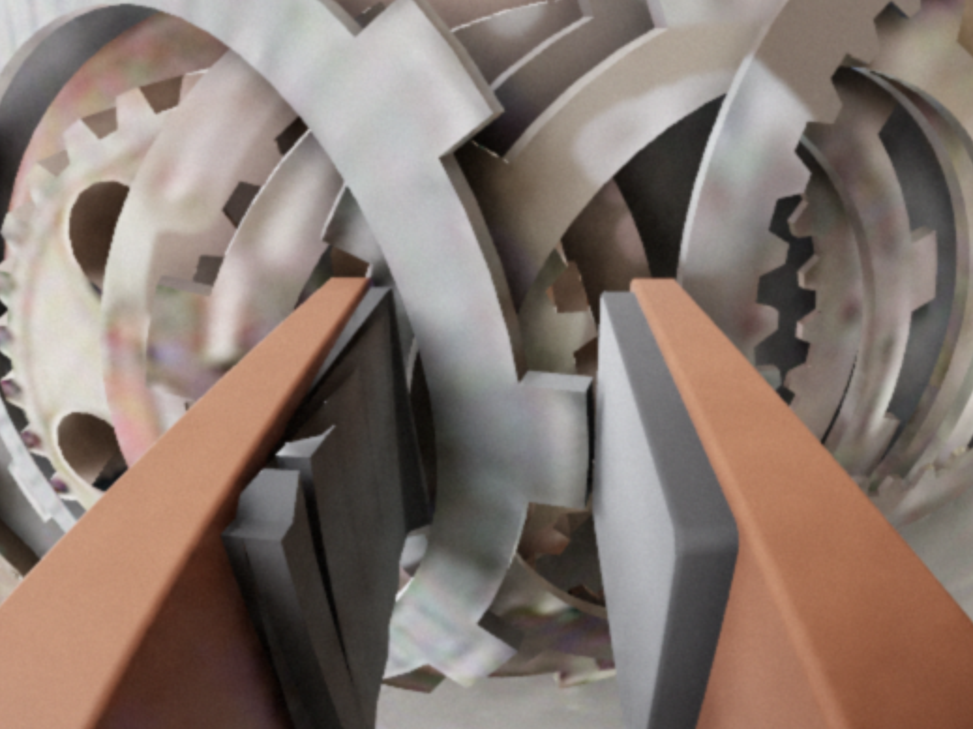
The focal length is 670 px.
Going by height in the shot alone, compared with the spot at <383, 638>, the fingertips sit higher.
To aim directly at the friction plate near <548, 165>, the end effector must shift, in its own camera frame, up.
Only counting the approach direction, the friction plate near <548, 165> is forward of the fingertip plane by 0.6 cm.
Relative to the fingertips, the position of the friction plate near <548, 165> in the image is higher.
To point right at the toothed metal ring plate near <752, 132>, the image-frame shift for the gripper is up.
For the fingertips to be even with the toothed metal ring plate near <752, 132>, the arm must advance 1.0 cm.
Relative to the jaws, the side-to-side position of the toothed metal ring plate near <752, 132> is 2.7 cm to the right.
